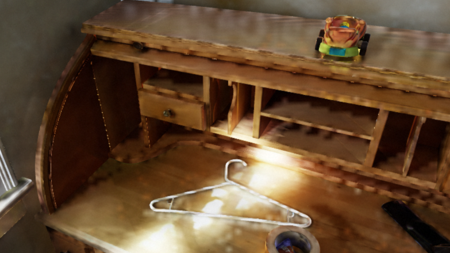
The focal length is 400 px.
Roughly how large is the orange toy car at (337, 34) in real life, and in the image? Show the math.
True span: about 10.4 cm
Opposite edges: (320, 30), (368, 42)
Span in pixels = sqrt((368 - 320)^2 + (42 - 30)^2) = 49 px
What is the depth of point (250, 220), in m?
1.018
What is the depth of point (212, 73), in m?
0.920
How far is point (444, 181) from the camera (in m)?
0.842
